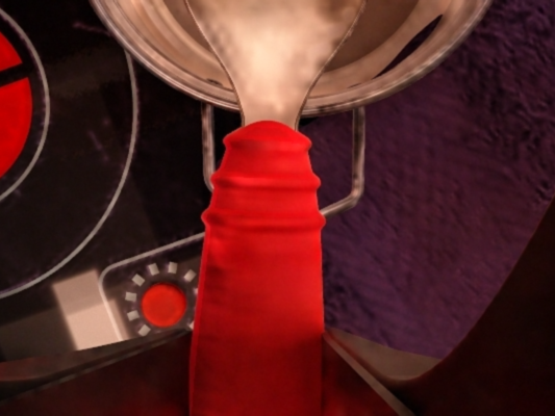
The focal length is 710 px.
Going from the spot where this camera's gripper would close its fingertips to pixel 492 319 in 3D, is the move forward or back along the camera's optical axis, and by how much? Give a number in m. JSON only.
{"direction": "back", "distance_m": 0.092}

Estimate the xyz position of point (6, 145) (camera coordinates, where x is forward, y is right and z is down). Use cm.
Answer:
(18.9, -7.2, -1.7)

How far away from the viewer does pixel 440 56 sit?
15.3 cm

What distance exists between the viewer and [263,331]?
10.6 cm

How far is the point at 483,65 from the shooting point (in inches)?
6.77

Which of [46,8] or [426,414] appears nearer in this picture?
[426,414]

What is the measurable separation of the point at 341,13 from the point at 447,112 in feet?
0.224

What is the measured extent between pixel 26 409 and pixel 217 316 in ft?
0.189

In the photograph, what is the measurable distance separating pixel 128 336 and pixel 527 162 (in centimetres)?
11.4

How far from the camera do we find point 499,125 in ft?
0.570

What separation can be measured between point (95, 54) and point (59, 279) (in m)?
0.061

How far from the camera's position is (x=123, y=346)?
8.2cm

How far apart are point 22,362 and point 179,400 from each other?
0.039 m

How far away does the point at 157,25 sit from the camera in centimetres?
18.2

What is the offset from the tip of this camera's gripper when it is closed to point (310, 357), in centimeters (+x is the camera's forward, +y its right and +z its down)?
(-1.1, 0.9, -0.1)

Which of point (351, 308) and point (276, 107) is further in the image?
point (351, 308)

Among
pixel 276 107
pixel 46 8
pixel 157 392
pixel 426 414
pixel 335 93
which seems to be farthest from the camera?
pixel 46 8

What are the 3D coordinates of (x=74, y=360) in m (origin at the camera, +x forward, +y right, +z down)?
(0.069, -0.020, 0.015)

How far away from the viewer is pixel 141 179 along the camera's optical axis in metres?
0.189

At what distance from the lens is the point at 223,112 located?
187mm

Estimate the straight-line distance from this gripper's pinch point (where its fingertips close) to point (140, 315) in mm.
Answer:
80

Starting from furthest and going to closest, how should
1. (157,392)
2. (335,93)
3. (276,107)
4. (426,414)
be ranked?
(335,93)
(276,107)
(157,392)
(426,414)

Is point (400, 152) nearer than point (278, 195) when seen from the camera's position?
No

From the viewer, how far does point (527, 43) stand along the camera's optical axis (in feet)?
0.560

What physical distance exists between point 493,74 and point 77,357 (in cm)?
13.3

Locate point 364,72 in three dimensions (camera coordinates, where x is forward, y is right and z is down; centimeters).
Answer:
(18.2, 2.3, -3.5)

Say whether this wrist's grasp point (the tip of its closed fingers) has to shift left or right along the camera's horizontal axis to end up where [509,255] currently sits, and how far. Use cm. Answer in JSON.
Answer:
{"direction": "right", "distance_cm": 6.3}
